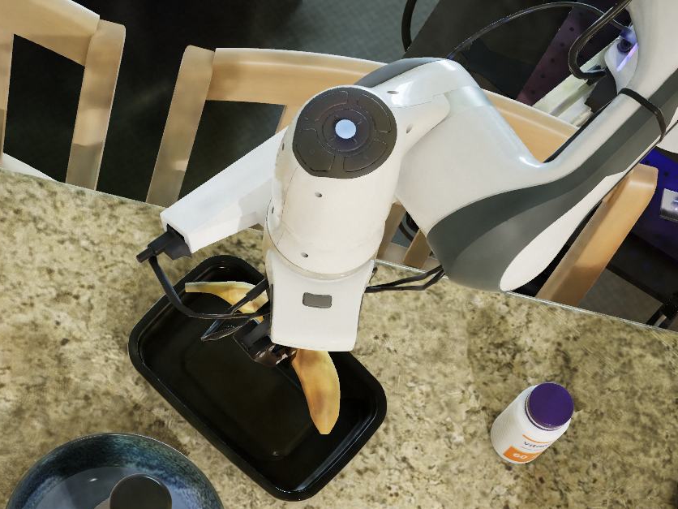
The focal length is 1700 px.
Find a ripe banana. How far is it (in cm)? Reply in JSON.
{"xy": [325, 397], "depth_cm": 143.4}
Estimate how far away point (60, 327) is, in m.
1.53
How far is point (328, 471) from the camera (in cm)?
147.4
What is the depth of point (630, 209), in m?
1.63
